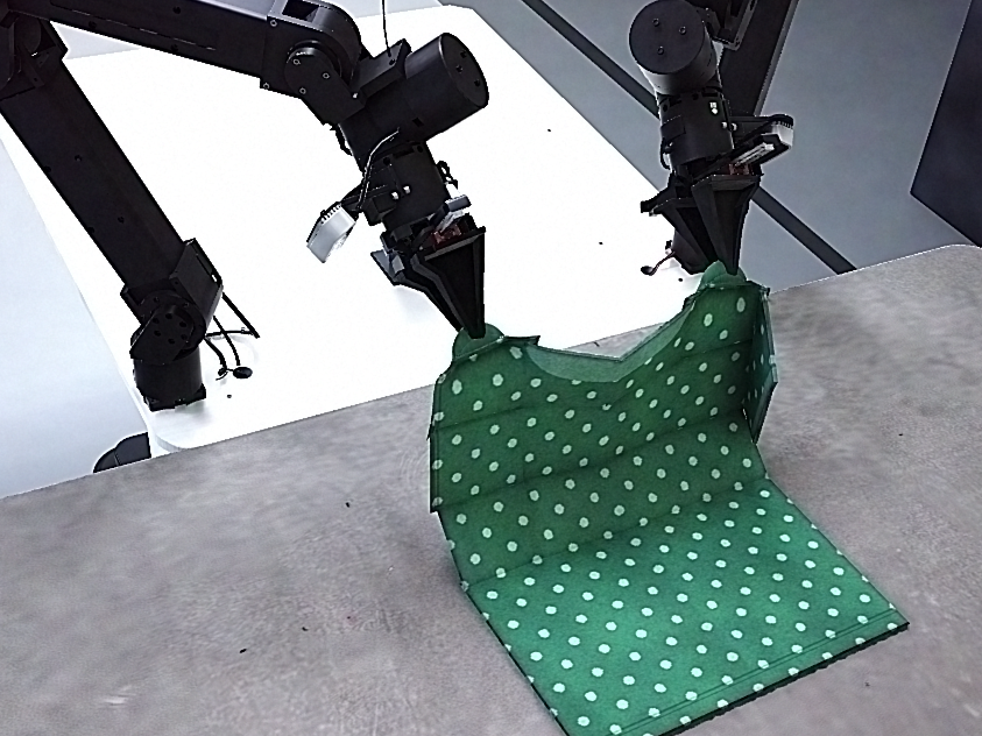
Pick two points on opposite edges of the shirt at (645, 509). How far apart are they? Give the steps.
True size: about 31.1 cm
Edges: (579, 351), (727, 706)
Size in pixels = sqrt((727 - 579)^2 + (706 - 351)^2) = 385 px
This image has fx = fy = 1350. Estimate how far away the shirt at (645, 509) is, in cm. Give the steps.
Depth = focal length * true size / size in pixels = 1350 * 31.1 / 385 = 109.1 cm
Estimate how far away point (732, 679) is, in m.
1.087
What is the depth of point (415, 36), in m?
1.810
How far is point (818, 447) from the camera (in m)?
1.312
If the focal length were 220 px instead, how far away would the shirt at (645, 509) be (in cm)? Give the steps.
Depth = focal length * true size / size in pixels = 220 * 31.1 / 385 = 17.8 cm
